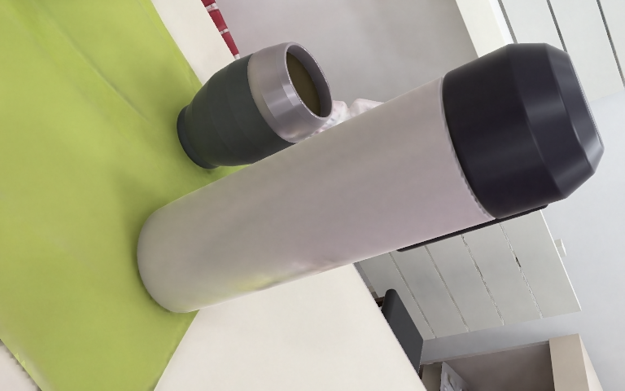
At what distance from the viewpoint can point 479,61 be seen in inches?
10.29

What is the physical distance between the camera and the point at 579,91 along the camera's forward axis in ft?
0.770

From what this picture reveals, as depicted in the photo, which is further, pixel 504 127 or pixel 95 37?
pixel 95 37

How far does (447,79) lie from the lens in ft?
0.874

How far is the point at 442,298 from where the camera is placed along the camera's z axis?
1818 mm

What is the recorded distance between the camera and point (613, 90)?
1.658 meters

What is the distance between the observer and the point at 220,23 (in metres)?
1.618

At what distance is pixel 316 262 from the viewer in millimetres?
306

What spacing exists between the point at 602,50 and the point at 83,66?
1.642 meters

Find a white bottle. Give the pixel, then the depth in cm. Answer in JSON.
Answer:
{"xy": [256, 208], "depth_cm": 30.7}

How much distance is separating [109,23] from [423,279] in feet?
5.060

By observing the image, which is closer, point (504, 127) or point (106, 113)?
point (504, 127)

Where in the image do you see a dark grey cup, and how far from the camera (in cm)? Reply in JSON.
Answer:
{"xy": [240, 120], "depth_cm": 39.2}

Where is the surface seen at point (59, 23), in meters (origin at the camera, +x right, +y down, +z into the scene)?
(-0.172, -0.117, 0.368)

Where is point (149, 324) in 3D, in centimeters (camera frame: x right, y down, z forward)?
(-10.7, 8.5, 35.5)

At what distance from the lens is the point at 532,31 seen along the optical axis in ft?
5.373

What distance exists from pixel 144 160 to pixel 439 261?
146.9cm

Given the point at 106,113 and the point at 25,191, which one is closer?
the point at 25,191

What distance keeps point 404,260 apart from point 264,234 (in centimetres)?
152.6
